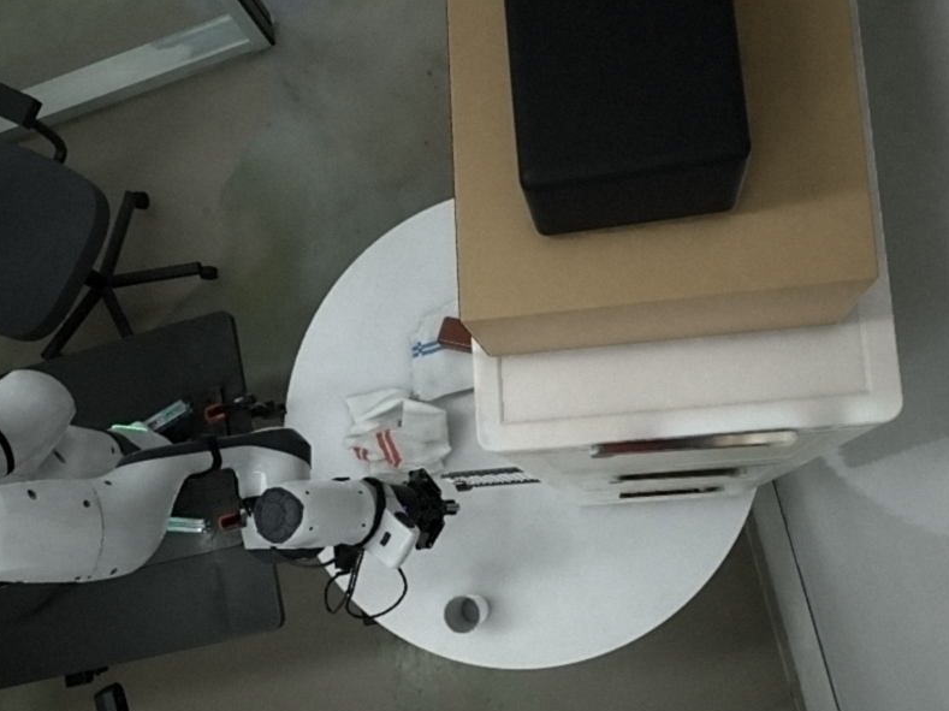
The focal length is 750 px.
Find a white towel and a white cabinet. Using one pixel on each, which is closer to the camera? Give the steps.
White towel: at (377, 431), depth ≈ 138.9 cm
White cabinet: at (659, 450), depth ≈ 54.4 cm
Comparison: 54.4 < 138.9
Closer: white cabinet
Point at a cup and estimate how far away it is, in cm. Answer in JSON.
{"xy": [463, 620], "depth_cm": 136.5}
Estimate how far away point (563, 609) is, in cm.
134.7
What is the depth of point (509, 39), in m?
0.413
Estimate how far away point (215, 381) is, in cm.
143.0
